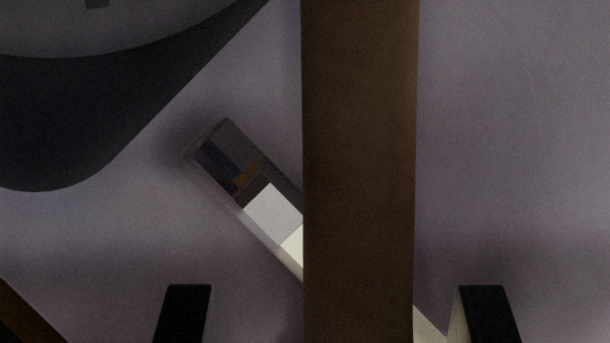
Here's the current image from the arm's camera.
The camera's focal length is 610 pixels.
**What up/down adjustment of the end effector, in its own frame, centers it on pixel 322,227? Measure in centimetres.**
1.4 cm up.

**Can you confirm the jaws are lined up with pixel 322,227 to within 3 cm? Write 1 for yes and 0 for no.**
1

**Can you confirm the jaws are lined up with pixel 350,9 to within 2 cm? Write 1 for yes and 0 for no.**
0

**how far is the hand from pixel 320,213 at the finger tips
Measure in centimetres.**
About 1.8 cm.

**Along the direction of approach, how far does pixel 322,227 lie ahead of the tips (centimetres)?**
About 0.8 cm.

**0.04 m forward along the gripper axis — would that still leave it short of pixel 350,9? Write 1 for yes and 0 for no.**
0

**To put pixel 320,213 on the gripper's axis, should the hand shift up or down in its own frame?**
Up.

